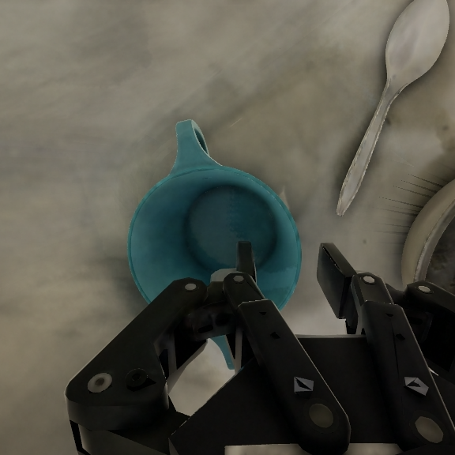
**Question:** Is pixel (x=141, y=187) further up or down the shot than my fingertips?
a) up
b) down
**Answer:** a)

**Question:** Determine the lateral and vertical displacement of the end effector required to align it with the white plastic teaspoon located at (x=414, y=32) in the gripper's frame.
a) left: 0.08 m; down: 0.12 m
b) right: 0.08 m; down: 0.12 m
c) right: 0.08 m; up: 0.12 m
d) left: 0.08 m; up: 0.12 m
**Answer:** c)

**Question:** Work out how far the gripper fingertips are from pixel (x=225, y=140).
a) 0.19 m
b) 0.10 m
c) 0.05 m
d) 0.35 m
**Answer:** b)

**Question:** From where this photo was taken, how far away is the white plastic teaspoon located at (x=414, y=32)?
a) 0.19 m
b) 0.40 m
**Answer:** a)

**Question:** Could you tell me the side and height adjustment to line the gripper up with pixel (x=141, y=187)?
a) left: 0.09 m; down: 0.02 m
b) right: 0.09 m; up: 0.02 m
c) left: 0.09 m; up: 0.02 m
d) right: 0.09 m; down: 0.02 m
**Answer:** c)

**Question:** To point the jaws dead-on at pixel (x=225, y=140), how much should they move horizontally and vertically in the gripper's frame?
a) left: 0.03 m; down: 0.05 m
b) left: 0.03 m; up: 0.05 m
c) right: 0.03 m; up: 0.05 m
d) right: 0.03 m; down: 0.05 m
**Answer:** b)

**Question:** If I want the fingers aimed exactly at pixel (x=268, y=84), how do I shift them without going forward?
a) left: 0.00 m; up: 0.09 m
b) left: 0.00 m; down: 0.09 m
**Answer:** a)

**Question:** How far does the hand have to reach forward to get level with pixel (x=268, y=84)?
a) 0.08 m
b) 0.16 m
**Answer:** a)

